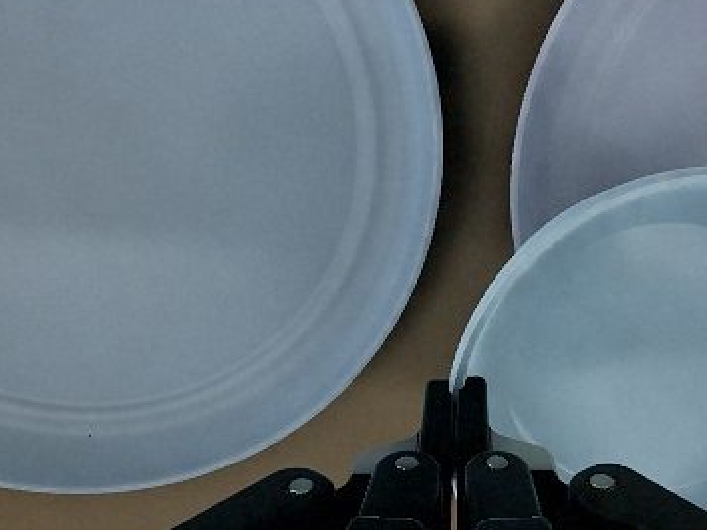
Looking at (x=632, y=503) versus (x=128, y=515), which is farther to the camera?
(x=128, y=515)

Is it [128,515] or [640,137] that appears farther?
[128,515]

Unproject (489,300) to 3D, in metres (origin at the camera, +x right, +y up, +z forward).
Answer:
(0.030, -0.008, 0.178)

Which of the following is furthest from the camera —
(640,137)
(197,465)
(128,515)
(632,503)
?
(128,515)

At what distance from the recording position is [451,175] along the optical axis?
26.6 cm

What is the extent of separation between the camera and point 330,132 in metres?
0.259

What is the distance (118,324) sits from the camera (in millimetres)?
284

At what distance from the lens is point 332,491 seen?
0.487 ft

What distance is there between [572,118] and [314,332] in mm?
109

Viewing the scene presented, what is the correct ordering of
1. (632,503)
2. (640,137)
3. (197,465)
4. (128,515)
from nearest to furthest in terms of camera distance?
1. (632,503)
2. (640,137)
3. (197,465)
4. (128,515)

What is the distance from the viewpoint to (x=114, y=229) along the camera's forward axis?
0.896 feet

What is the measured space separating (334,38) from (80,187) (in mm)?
92

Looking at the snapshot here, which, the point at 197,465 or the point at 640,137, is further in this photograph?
the point at 197,465

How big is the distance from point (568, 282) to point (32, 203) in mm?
167

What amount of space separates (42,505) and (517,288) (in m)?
0.196

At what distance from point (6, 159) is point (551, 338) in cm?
17.3

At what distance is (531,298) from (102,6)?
0.496 feet

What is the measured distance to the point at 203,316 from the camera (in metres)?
0.281

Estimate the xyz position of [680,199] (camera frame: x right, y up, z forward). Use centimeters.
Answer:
(8.4, 1.7, 20.4)

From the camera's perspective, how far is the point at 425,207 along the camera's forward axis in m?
0.253

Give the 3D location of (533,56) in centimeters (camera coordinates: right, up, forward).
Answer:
(5.7, 6.6, 25.2)

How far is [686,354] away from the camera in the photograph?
219 mm

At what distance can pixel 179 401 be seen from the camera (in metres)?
0.290
